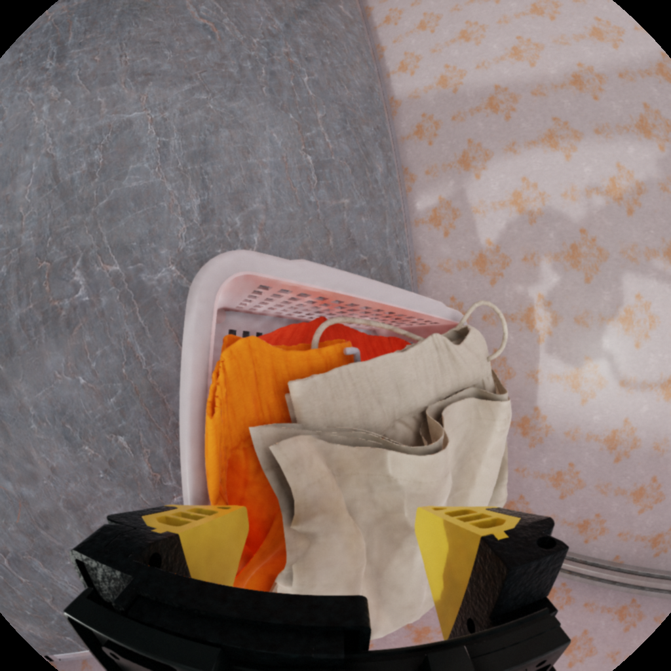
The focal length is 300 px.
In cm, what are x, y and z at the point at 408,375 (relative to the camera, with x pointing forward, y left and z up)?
(18.7, -4.7, -2.5)

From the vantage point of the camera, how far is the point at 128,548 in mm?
46

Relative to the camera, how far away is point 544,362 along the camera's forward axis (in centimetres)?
30.2

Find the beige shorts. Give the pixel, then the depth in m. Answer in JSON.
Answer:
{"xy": [328, 474], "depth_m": 0.130}

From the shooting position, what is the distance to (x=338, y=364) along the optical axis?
0.184 metres

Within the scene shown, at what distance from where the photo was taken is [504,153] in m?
0.285

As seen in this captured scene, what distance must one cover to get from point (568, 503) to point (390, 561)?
0.304m

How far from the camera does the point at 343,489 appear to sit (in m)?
0.157

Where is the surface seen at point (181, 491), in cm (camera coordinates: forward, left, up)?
(20.9, 13.2, -13.4)

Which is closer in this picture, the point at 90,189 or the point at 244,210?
the point at 90,189

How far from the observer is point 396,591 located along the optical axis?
0.178 metres

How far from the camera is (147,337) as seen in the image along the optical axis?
0.640ft

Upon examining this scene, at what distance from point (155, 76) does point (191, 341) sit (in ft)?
0.855

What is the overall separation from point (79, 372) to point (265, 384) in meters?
0.149

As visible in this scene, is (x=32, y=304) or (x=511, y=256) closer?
(x=32, y=304)

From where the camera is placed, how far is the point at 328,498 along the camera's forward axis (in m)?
0.123

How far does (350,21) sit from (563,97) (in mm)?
364
